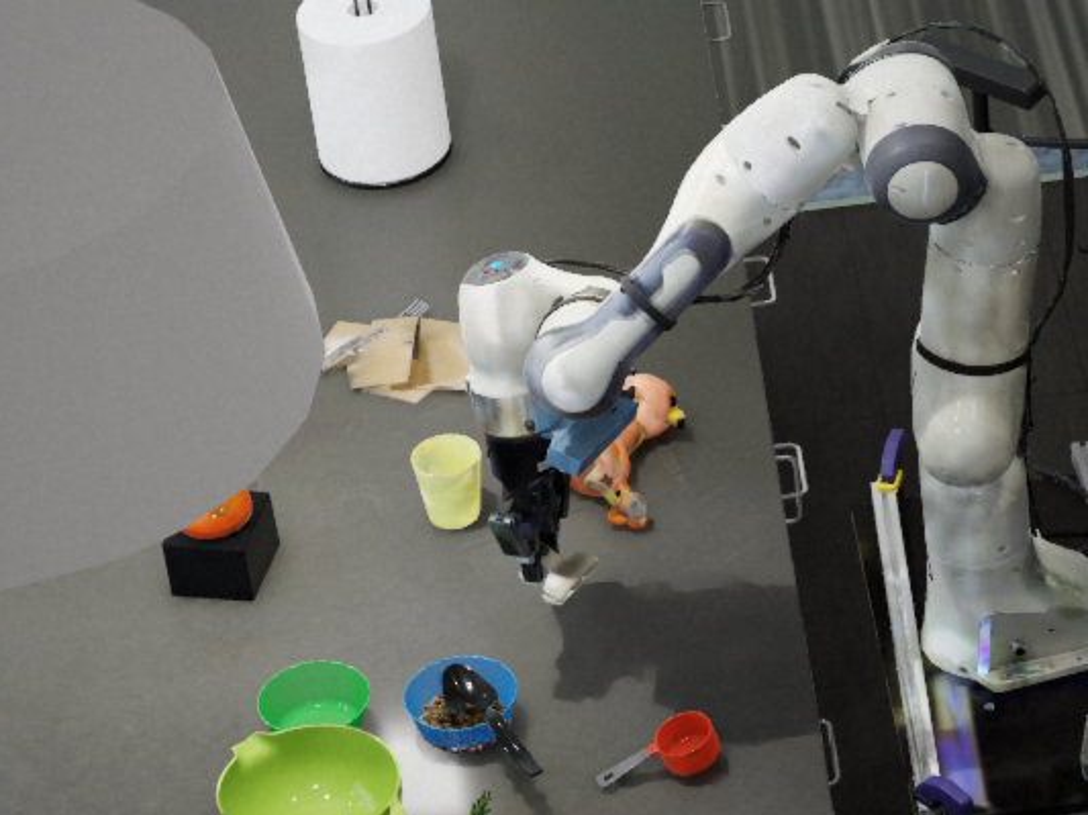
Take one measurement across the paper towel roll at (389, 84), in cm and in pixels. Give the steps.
Physical size ≈ 16.3 cm
Opposite edges: (310, 96), (440, 77)
Apparent size = sqrt((440 - 310)^2 + (96 - 77)^2) = 131 px
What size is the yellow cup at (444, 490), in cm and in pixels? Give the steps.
Physical size ≈ 10.4 cm
Opposite edges: (444, 435), (444, 529)
Apparent size = 529 - 435 = 94 px
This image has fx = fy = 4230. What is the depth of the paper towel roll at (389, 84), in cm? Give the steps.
Depth = focal length * physical size / apparent size = 4230 * 16.3 / 131 = 526.3 cm
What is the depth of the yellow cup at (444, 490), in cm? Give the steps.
Depth = focal length * physical size / apparent size = 4230 * 10.4 / 94 = 468.0 cm
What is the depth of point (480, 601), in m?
4.597
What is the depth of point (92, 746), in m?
4.481
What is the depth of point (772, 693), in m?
4.412
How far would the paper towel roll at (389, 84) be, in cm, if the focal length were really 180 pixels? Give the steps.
Depth = focal length * physical size / apparent size = 180 * 16.3 / 131 = 22.4 cm
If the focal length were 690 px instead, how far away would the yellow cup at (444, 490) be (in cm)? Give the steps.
Depth = focal length * physical size / apparent size = 690 * 10.4 / 94 = 76.3 cm
